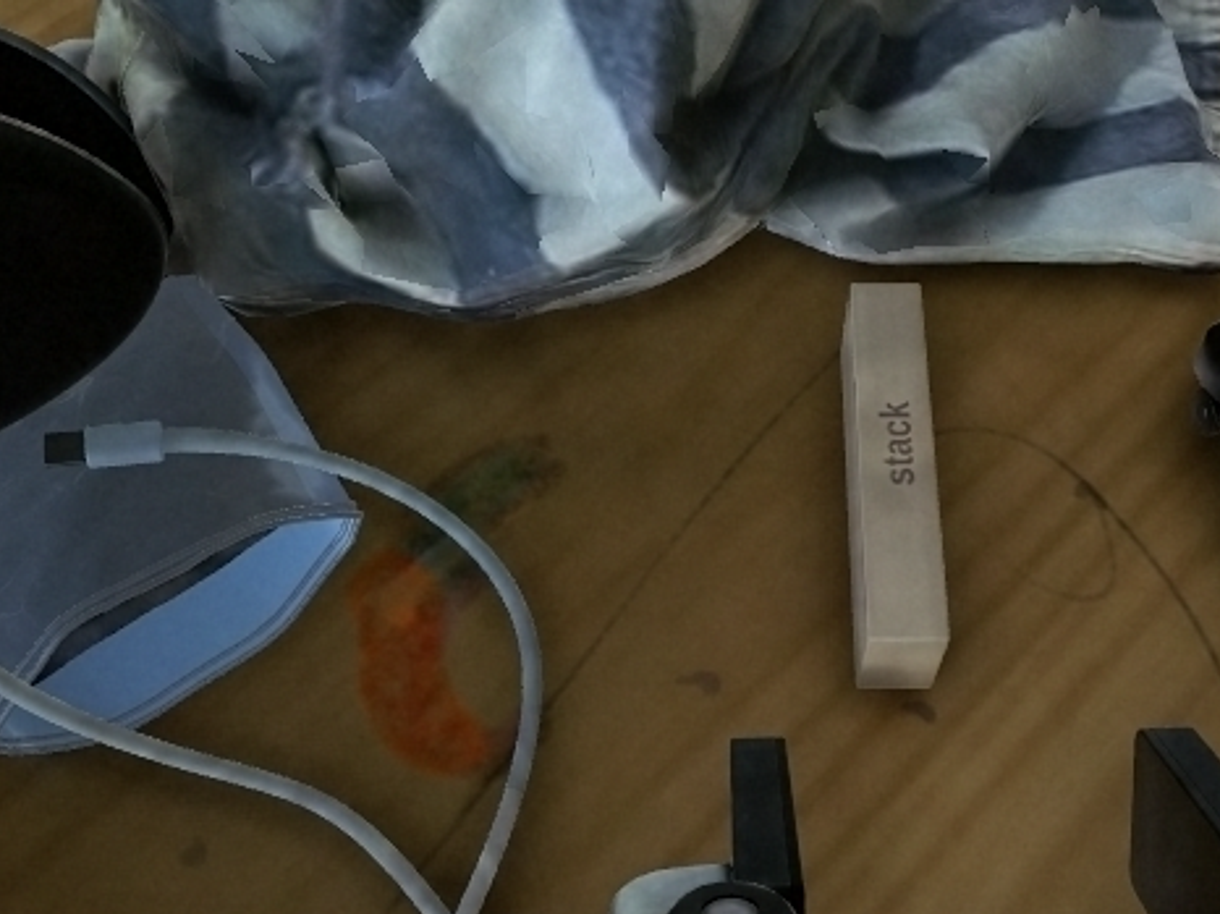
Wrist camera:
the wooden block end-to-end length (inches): 3
